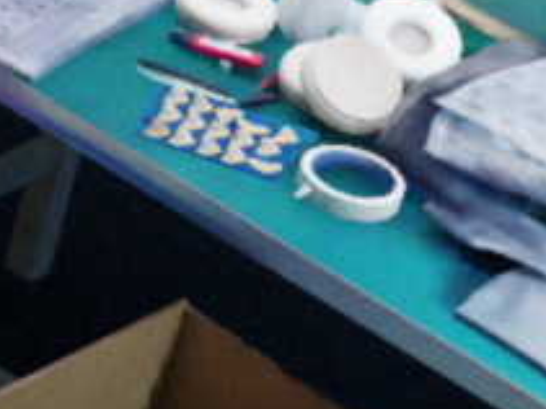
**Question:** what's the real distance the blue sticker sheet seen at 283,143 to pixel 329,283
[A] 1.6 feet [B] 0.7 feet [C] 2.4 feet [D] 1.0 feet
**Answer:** B

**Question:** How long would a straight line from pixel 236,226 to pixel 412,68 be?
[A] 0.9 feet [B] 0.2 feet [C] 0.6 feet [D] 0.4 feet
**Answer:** A

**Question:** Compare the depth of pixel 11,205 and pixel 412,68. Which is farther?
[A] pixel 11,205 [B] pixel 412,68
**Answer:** A

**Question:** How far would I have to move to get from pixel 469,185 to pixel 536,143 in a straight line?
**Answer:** 0.2 feet.

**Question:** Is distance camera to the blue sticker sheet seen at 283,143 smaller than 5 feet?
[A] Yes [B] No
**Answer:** B

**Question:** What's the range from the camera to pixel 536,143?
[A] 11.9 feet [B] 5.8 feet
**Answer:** A

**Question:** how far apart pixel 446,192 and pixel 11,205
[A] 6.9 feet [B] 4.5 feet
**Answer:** B

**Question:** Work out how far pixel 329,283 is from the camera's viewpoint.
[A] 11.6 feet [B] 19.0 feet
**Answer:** A

